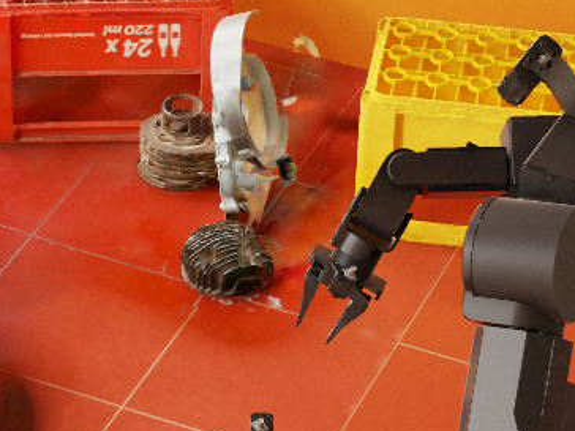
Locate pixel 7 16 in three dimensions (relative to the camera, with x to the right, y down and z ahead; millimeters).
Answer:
(-437, -310, 4125)

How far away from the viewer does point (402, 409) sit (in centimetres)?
377.4

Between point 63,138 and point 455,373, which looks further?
point 63,138

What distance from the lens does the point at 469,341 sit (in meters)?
3.903

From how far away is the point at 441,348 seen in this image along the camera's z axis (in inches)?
153.10

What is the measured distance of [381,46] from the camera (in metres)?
4.082

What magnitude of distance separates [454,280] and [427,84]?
30.0cm

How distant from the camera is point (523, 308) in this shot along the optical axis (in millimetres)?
2676

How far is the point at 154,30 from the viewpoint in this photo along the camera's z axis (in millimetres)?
4179

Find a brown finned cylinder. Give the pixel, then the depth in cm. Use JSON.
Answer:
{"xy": [182, 134], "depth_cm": 415.3}

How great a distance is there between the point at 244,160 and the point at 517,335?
1430 millimetres

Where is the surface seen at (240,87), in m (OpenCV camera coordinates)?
(-0.070, -0.193, 3.995)

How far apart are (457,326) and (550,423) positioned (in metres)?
1.253

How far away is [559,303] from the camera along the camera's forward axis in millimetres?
2670

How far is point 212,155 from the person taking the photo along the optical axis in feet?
13.601

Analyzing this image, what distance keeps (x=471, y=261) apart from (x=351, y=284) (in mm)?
564
